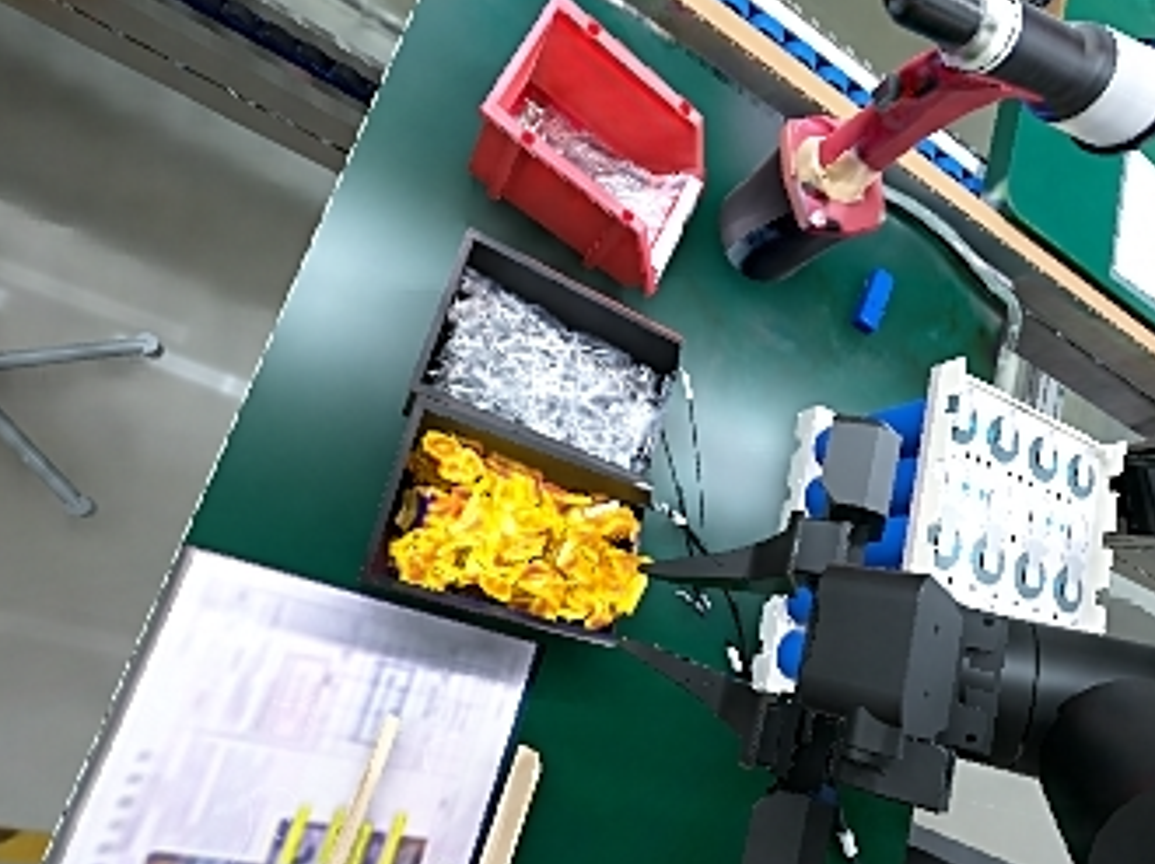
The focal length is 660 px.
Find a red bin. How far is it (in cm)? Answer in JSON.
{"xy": [596, 78], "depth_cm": 45.4}
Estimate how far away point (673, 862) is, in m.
0.489
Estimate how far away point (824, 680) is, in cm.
19.9
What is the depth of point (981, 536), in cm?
44.0
